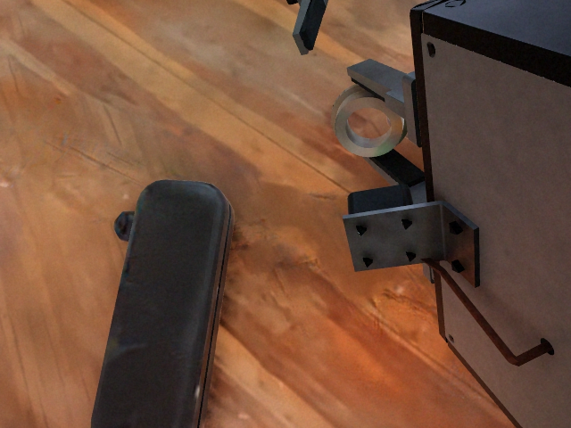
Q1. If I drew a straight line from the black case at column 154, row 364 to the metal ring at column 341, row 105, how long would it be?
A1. 9.7 in

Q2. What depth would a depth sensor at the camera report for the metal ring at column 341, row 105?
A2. 9.7 in

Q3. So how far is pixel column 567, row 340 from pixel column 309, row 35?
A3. 7.8 in

